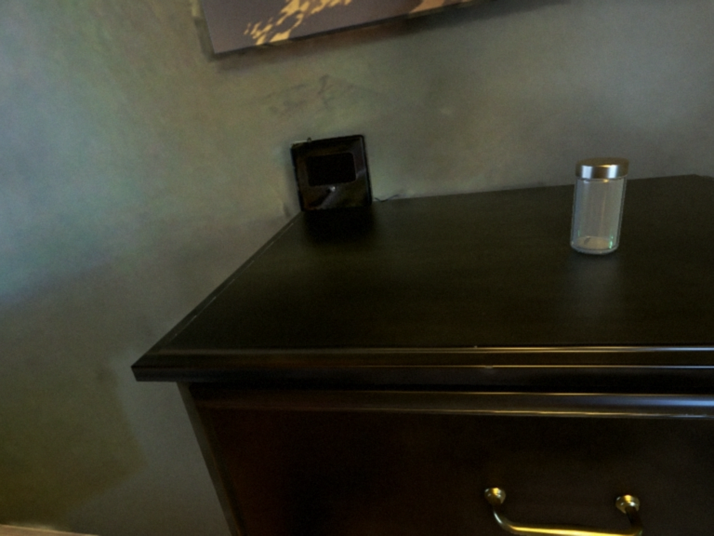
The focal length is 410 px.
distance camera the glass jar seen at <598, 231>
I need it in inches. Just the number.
15.8

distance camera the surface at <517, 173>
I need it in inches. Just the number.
27.4

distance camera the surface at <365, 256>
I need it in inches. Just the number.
19.5

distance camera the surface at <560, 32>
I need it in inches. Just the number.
23.9

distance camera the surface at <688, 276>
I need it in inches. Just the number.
13.8

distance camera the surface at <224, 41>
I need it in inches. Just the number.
26.0

